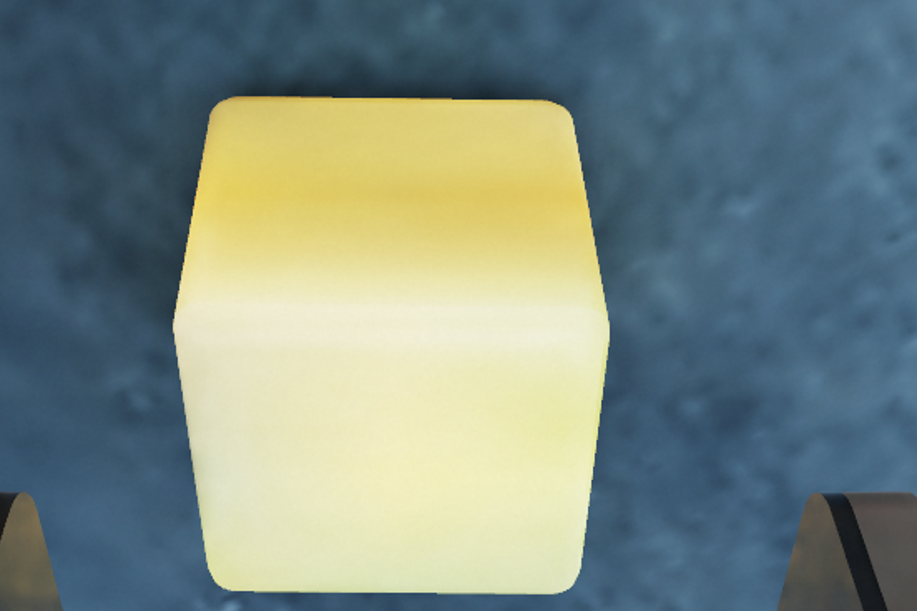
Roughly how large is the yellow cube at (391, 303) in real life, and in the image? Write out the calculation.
True span ≈ 4.7 cm
Edges: (387, 592), (394, 98)
Span in pixels = √((394 − 387)² + (592 − 98)²) = 494 px
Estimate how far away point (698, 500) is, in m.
0.18
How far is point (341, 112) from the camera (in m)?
0.14
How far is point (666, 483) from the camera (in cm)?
17.5
